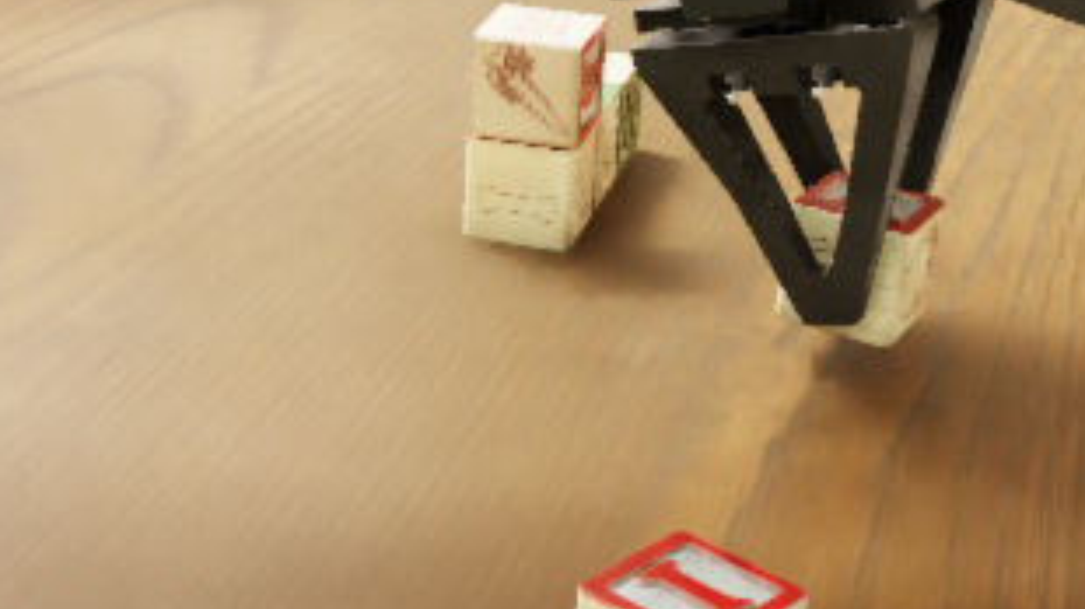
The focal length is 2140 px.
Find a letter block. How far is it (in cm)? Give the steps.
Location: (918, 225)
Endpoints: (857, 339), (941, 200)
Apparent span = √((941 − 857)² + (339 − 200)²) = 162 px
Physical span ≈ 4.1 cm
Depth = focal length × physical span ÷ apparent span = 2140 × 4.1 ÷ 162 = 54.2 cm
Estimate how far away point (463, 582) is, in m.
0.43
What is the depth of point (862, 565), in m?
0.44
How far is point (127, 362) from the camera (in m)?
0.51
